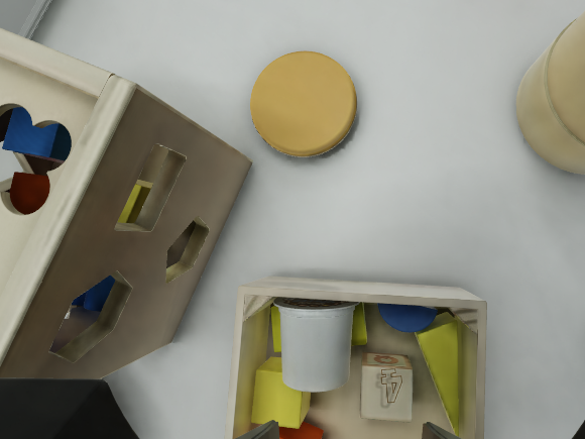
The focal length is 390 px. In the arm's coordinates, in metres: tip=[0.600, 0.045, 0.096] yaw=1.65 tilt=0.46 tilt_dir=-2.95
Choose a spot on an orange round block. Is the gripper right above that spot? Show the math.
Orange round block: pixel (312, 107)
Going straight down, the gripper lands at: (359, 346)
Offset right in the picture ~ -0.032 m
Offset up in the picture ~ 0.160 m
Picture right, in the arm's axes = (cos(yaw), sin(yaw)) = (cos(1.65), sin(1.65)) = (-0.079, 0.997)
Picture up, in the arm's axes = (-sin(yaw), cos(yaw)) = (-0.997, -0.079)
Move = offset right * picture right + offset up * picture up = -0.032 * (-0.079, 0.997) + 0.160 * (-0.997, -0.079) = (-0.157, -0.045) m
New position = tip + move = (0.600, 0.045) + (-0.157, -0.045) = (0.443, 0.000) m
Length of the move = sqrt((-0.157)**2 + (-0.045)**2) = 0.163 m
Lined up (within 0.02 m)? 0.163 >= 0.02, so no
